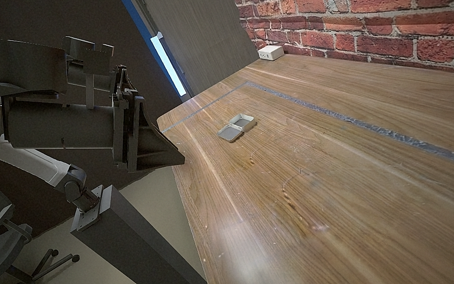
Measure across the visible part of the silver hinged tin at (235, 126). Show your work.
True span ≈ 12.4 cm
Edges: (221, 137), (250, 116)
Apparent span = sqrt((250 - 221)^2 + (137 - 116)^2) = 36 px
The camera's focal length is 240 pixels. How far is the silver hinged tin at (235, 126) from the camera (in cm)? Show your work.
Depth = focal length * true span / apparent span = 240 * 12.4 / 36 = 82.7 cm
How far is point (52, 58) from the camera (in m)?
0.26
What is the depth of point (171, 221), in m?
1.90
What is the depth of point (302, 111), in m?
0.73
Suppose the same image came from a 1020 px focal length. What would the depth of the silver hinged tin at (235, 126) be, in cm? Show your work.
Depth = focal length * true span / apparent span = 1020 * 12.4 / 36 = 351.3 cm
